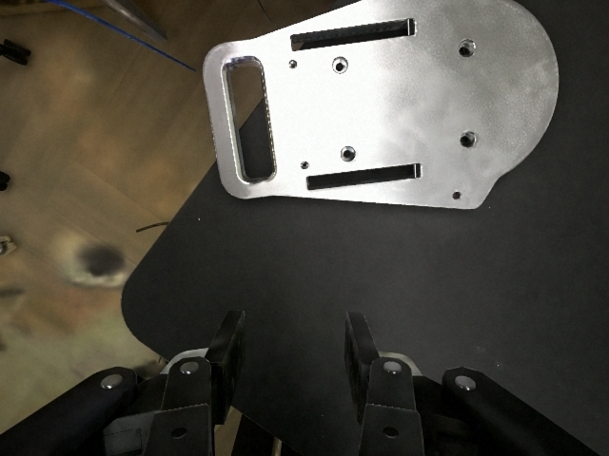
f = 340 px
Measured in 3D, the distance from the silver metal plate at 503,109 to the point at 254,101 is 0.856 m.
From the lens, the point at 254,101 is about 1.018 m away.
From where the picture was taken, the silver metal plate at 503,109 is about 0.275 m away.
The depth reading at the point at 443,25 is 0.263 m.
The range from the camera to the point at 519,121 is 0.277 m.
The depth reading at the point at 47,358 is 1.227 m.
